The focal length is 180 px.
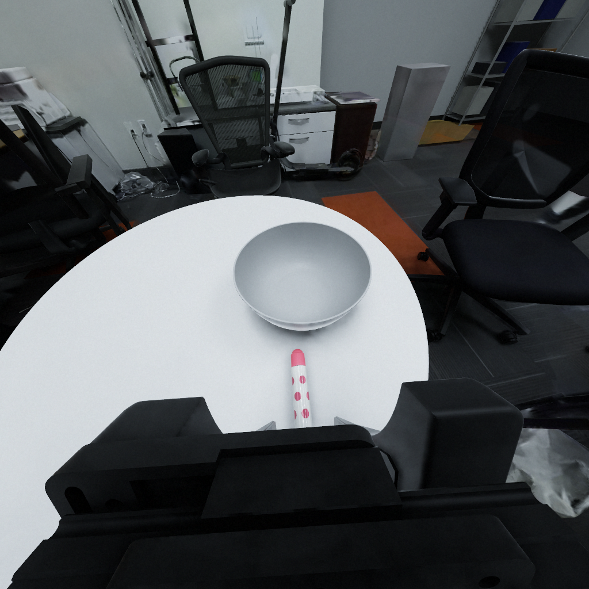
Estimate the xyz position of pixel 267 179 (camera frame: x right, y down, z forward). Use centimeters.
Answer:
(-18.5, -78.0, 122.0)

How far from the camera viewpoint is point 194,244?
36.1 cm

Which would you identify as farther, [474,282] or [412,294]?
[474,282]

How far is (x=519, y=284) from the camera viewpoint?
62.6 centimetres

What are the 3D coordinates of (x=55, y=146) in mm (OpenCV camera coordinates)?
(-1376, -850, 1038)

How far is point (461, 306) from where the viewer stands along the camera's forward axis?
108.5 cm

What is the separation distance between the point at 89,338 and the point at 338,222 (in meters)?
0.457

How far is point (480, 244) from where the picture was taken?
72.4cm

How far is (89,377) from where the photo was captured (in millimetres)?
222

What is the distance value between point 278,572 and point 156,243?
468mm

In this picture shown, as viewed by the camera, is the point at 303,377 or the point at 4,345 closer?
the point at 303,377

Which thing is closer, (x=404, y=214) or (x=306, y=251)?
(x=306, y=251)

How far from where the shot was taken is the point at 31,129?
3.087 ft

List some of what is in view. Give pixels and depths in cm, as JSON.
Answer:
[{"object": "mesh office chair", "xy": [234, 107], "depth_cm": 114.5}, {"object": "polka dot tube", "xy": [305, 415], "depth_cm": 17.7}, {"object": "gray bowl", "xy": [332, 271], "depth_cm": 29.0}]

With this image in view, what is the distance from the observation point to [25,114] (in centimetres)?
92.3

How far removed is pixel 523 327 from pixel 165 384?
56.42 inches

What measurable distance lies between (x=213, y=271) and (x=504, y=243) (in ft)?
3.522

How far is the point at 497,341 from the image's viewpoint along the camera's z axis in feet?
3.134
